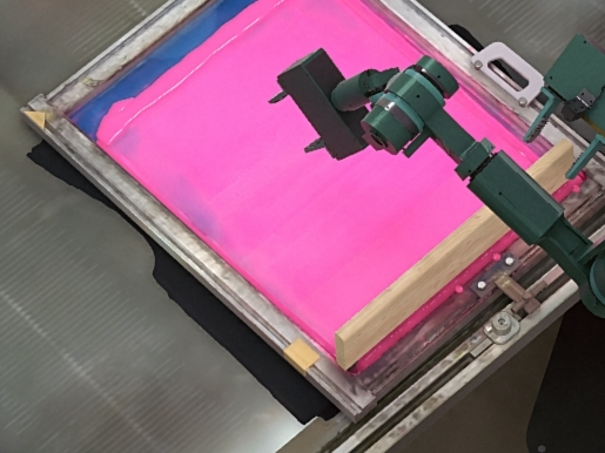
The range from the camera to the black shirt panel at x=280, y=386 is four hundred forty-eight centimetres.
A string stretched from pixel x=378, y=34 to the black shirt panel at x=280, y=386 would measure sixty-four centimetres.
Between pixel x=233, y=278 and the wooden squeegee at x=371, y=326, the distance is twenty-five centimetres.
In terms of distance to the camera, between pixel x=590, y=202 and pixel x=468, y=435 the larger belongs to pixel x=468, y=435.
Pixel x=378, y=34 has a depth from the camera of four hundred seventy-nine centimetres.
